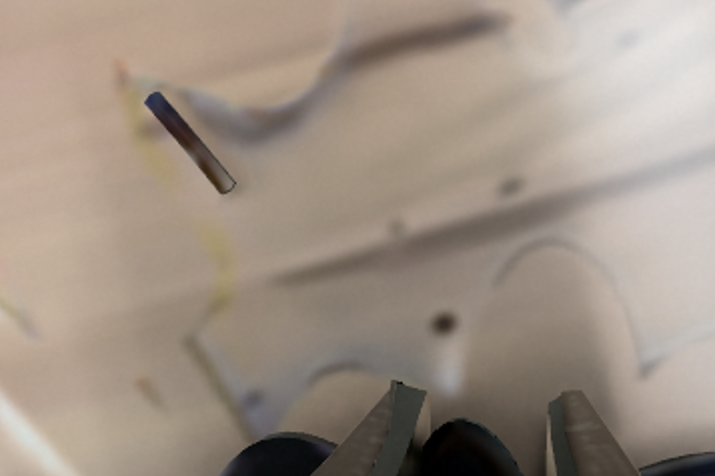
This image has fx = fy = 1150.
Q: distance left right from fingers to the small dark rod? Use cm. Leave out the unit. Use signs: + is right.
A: -3.9
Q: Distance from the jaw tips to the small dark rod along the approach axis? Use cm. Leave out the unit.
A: 2.9
